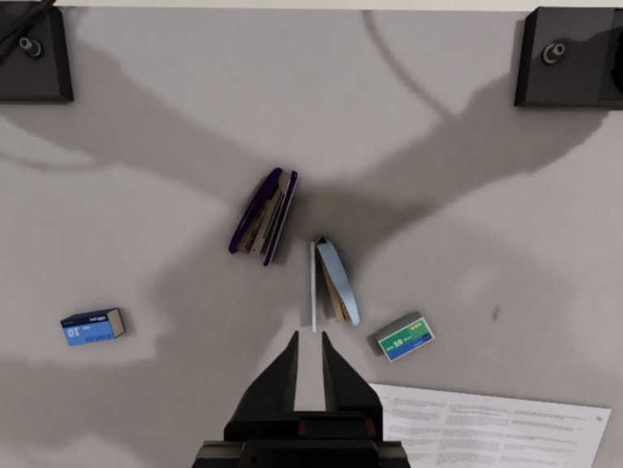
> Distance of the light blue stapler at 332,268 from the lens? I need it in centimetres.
19.7 centimetres.
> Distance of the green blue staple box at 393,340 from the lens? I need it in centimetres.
21.3 centimetres.
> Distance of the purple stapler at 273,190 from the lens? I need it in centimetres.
19.0 centimetres.
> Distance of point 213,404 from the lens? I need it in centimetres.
23.9 centimetres.
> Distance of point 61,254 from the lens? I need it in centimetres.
21.5 centimetres.
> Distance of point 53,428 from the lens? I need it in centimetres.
24.4 centimetres.
